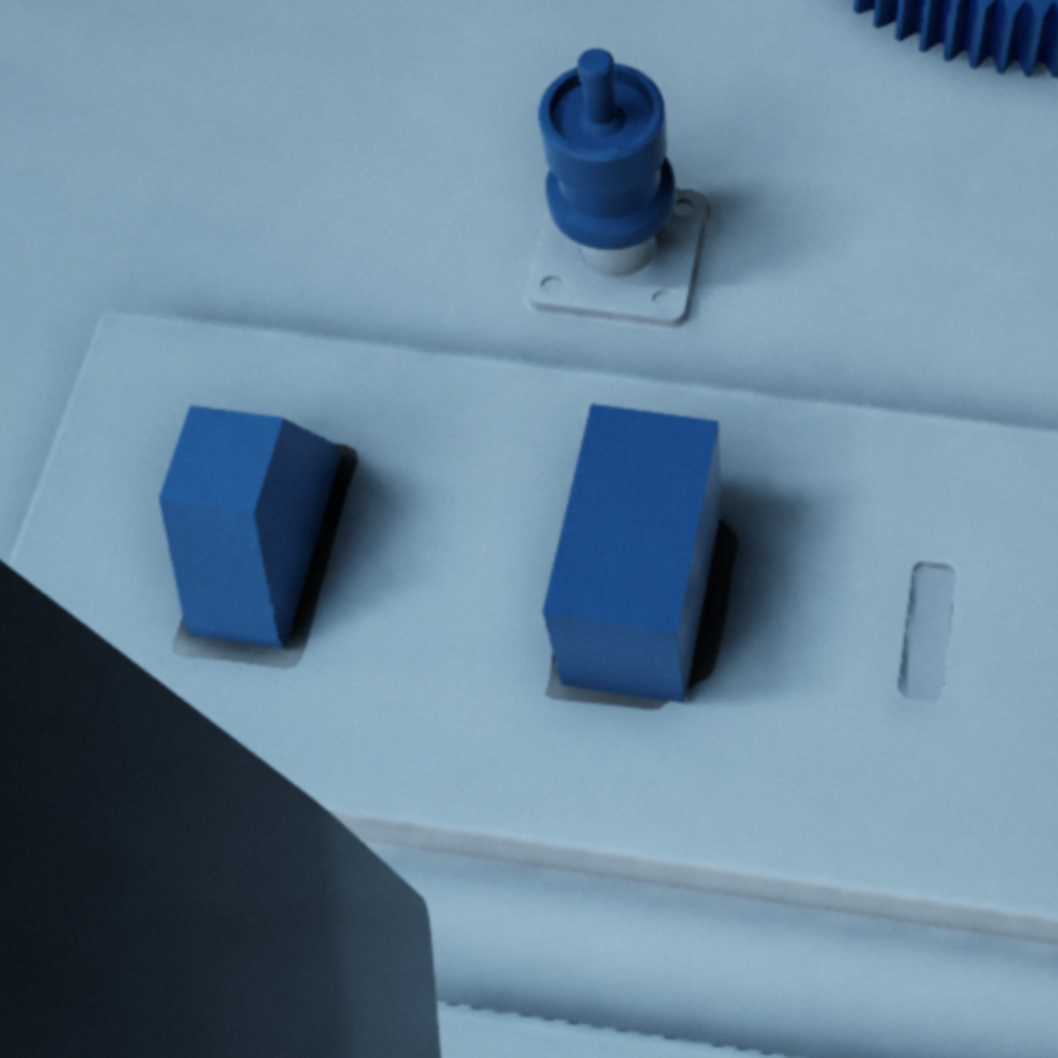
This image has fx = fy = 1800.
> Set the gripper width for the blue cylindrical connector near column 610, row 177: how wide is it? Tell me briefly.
About 0.5 inches.
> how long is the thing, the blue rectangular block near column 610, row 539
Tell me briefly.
1.0 inches or so.
